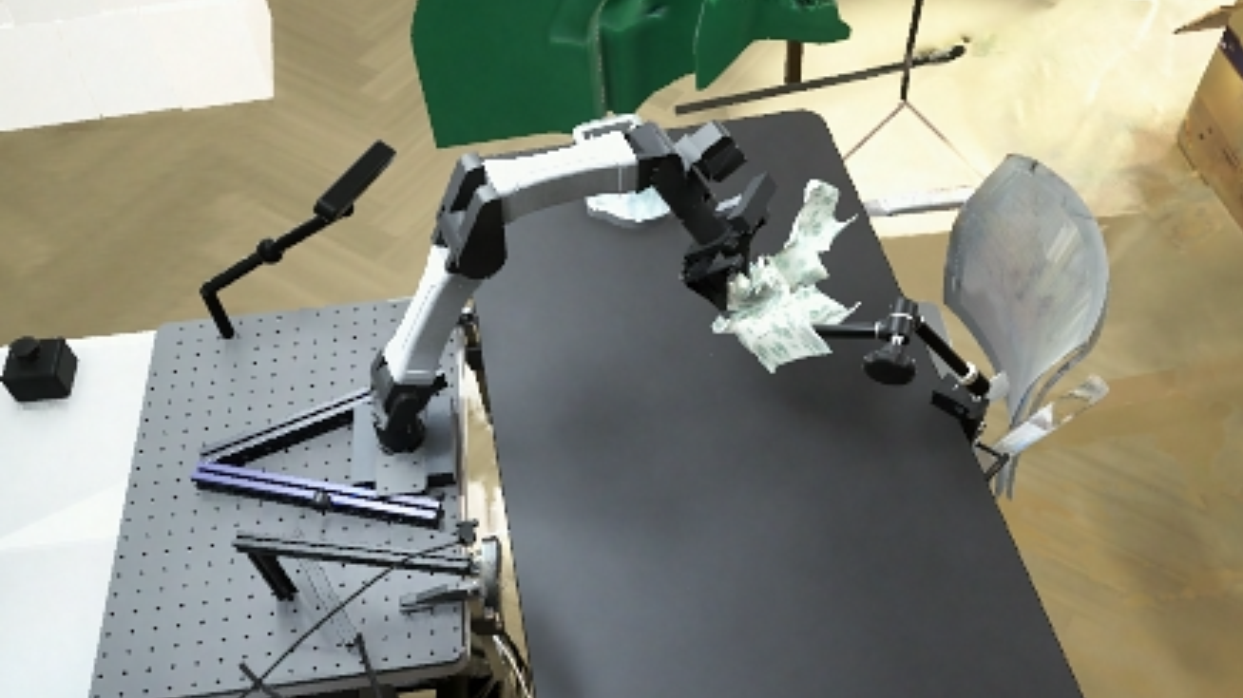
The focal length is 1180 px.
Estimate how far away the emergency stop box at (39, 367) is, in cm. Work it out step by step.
True size ~ 9.4 cm
Edges: (39, 339), (39, 400)
Apparent size = 400 - 339 = 61 px
Depth = focal length * true size / apparent size = 1180 * 9.4 / 61 = 181.8 cm
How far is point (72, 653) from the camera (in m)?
1.550
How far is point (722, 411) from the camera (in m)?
1.804
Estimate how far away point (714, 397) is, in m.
1.820
